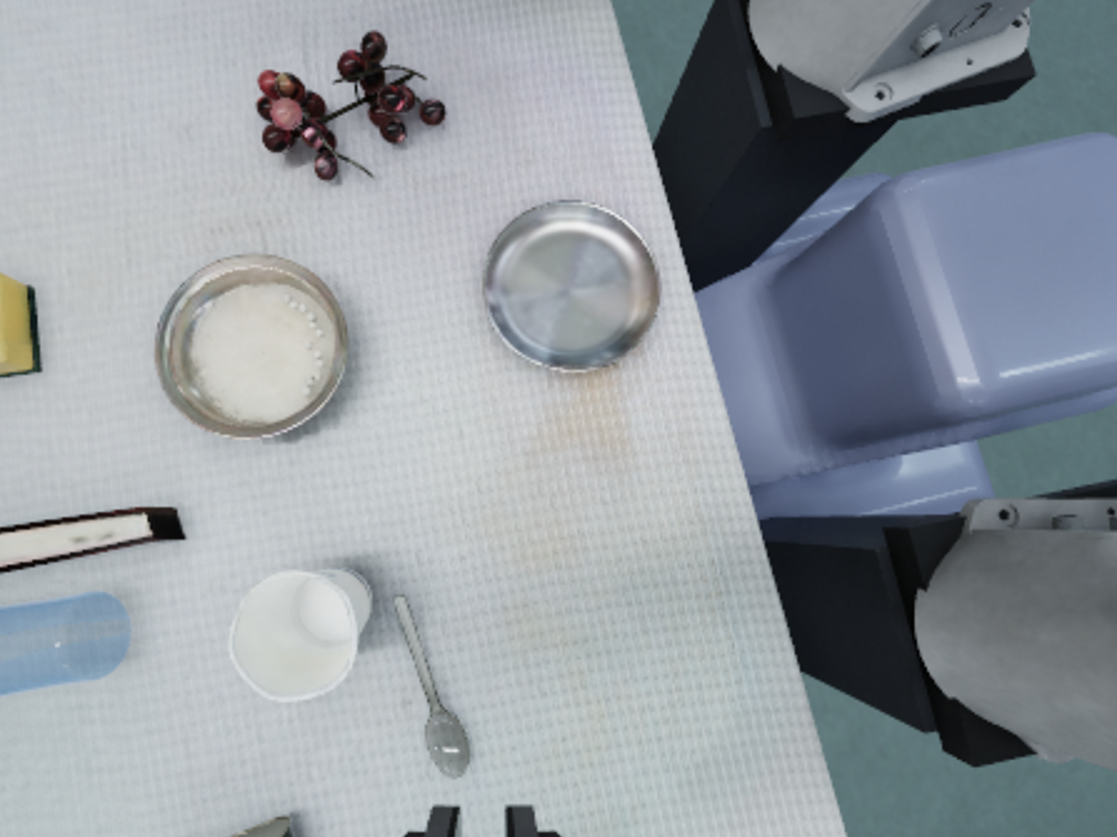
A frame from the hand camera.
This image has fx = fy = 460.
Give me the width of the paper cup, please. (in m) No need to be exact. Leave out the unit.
0.08
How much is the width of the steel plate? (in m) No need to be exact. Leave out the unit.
0.14
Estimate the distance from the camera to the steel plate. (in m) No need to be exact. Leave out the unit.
0.38
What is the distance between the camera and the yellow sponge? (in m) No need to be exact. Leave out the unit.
0.34
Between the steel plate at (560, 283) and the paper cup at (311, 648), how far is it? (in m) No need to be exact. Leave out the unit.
0.34
